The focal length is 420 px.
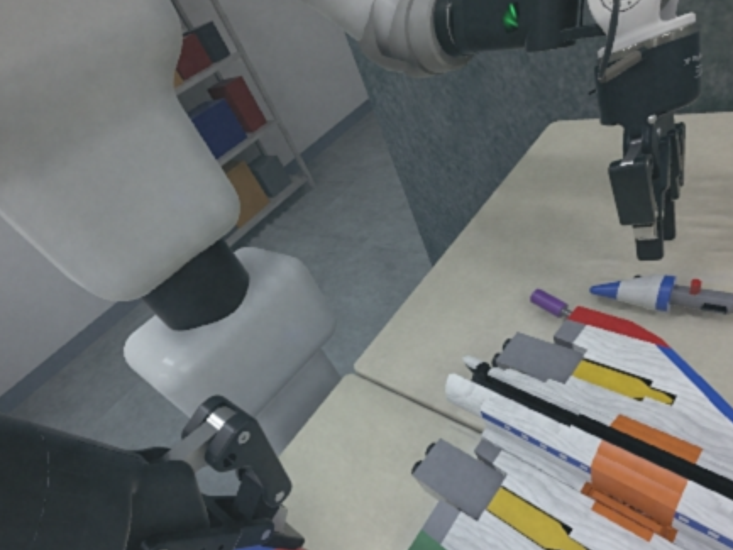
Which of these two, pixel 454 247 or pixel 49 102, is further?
pixel 454 247

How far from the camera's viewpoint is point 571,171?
643mm

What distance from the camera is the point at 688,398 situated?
0.750 ft

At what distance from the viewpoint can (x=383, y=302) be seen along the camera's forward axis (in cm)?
203.2

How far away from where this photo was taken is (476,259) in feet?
1.886

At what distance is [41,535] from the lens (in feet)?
0.350

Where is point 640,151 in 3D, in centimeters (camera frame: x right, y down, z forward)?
(22.3, -9.8, 33.7)

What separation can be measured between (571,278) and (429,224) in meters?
0.774

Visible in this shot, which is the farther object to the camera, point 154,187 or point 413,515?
point 154,187

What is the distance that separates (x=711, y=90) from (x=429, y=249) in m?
0.795

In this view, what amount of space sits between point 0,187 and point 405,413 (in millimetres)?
403

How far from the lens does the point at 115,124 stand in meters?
0.431

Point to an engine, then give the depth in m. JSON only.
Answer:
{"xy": [518, 354], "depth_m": 0.312}

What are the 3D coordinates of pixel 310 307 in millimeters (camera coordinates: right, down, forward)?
(-76, 51, 621)

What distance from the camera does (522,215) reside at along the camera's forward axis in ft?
1.998

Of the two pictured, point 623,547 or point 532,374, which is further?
point 532,374

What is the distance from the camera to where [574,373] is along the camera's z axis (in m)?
0.276

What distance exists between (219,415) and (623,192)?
1.119 feet

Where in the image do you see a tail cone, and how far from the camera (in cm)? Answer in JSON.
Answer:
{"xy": [715, 302], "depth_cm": 35.7}
